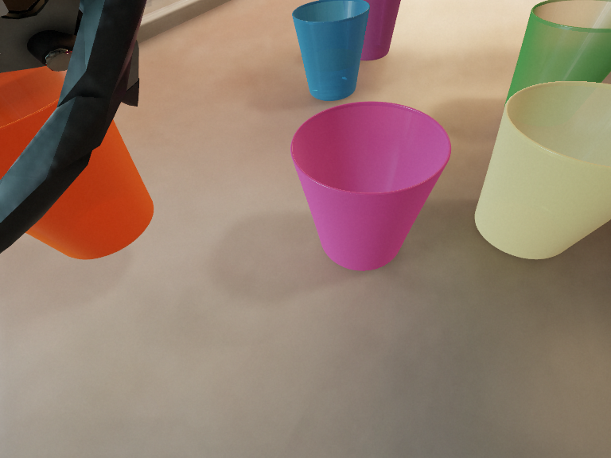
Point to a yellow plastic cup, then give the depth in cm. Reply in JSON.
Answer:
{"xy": [566, 199], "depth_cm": 13.8}

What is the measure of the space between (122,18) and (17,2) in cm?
6.1

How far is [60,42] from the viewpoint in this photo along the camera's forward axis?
0.08 m

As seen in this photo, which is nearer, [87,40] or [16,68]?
[87,40]

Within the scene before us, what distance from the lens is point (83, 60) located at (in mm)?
35

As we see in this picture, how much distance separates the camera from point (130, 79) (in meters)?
0.13

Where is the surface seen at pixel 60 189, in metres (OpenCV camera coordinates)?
(-0.034, -0.006, 0.040)

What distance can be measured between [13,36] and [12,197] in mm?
67

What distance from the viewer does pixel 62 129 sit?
0.04m

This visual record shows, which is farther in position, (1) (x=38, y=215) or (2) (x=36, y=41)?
(2) (x=36, y=41)

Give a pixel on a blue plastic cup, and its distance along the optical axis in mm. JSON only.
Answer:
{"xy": [330, 29], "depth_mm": 275}

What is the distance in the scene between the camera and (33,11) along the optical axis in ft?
0.23

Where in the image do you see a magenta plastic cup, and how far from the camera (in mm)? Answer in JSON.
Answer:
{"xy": [381, 164], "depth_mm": 195}

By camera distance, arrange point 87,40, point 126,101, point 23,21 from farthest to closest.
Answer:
point 126,101 → point 23,21 → point 87,40

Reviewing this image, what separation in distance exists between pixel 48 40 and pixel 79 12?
0.03 metres

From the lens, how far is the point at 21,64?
0.08 meters

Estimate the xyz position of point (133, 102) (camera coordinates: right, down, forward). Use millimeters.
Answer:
(-89, -66, 150)

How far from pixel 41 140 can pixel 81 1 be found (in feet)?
0.35

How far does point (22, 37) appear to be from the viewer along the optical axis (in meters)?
0.07

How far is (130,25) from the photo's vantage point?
3.5 cm
